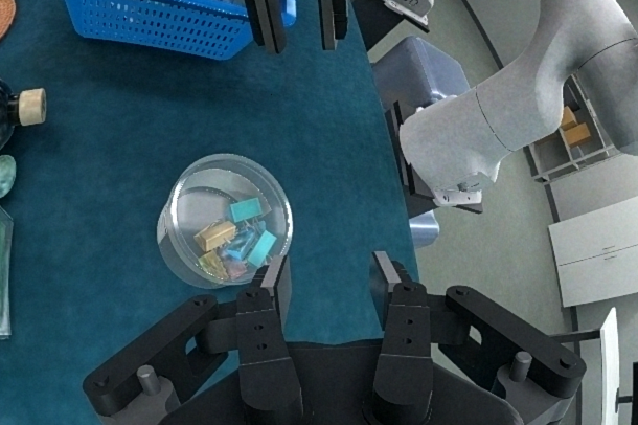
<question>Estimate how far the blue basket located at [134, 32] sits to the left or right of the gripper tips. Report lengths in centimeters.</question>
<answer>Left by 20.1 cm</answer>
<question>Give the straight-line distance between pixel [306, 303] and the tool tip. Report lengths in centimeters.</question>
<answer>About 18.4 cm</answer>
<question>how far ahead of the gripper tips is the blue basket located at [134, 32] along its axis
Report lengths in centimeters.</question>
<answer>About 16.8 cm</answer>
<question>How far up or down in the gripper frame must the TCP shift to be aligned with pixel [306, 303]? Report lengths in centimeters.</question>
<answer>Down by 10.2 cm</answer>
